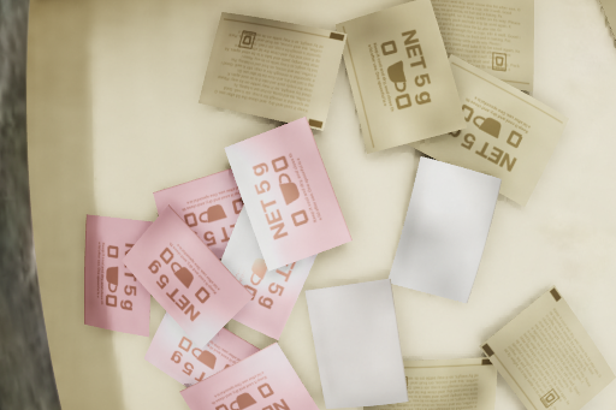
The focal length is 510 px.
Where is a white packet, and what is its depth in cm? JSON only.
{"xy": [440, 221], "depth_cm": 22.0}
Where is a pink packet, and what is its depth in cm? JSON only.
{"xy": [292, 188], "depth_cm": 22.2}
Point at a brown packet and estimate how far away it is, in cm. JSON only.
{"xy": [271, 51], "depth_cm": 22.9}
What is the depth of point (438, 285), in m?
0.222
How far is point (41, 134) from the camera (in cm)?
24.8
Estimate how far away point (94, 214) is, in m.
0.243
